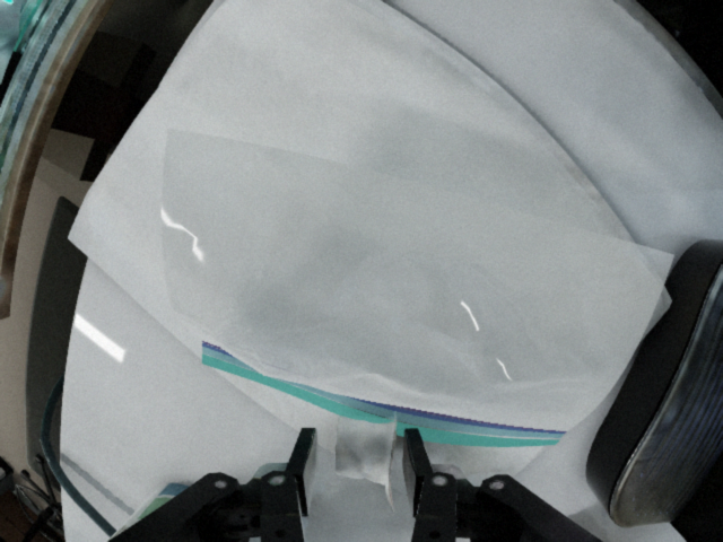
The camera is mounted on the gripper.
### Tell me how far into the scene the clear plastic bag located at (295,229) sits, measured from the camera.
Approximately 0.090 m.

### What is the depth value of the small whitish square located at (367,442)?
0.137 m, roughly.

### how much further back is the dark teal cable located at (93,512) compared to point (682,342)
About 0.036 m.

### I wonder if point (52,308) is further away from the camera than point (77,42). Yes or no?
Yes.

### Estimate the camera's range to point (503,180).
About 0.144 m from the camera.

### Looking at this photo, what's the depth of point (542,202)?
It's roughly 0.145 m from the lens.

